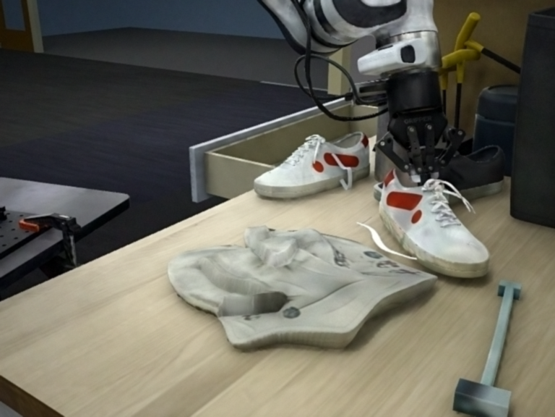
Measure how far the hex key at <468, 54> and the white shoe at <414, 221> are from each other. (Unit: centimeters) A rough figure will do. Number only.
Answer: 47
Based on this photo, what's the distance between the spot at pixel <403, 269> and the light grey cloth at <306, 305> in centimeters? A rough figure will do. Number only.
Answer: 17
So how far away from us is the white shoe at <414, 221> in this picture in centimeters? A rough figure will do. Number only.
Answer: 82
Guess how far the hex key at <468, 54> is from the lens. (Unit: centimeters) A rough figure will do. Number only.
Answer: 115
Between the spot at pixel <59, 315> and the spot at pixel <303, 281>, how far is it in centimeters? A rough figure will do. Number only.
Answer: 28
